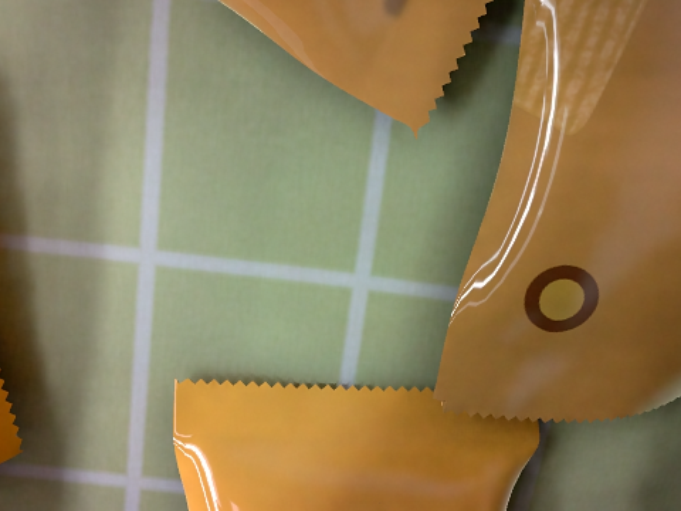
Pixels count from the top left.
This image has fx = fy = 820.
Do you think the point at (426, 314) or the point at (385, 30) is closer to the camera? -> The point at (385, 30).
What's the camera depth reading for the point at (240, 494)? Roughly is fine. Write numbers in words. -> Fifteen centimetres.
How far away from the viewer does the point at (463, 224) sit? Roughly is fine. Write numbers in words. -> Fifteen centimetres.
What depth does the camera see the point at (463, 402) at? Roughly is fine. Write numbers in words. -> Fourteen centimetres.
